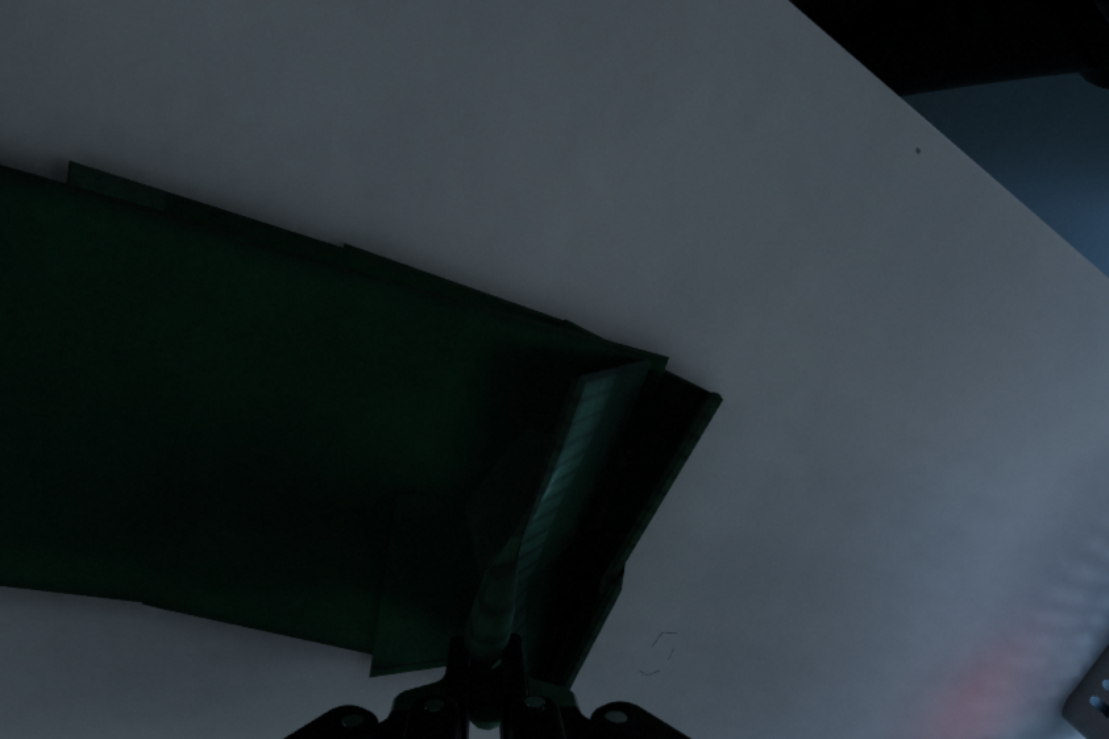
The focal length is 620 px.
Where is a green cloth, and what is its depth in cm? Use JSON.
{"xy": [123, 307], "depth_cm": 18.0}
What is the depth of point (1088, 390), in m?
0.38
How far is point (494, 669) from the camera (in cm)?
17.6
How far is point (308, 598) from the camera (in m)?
0.24
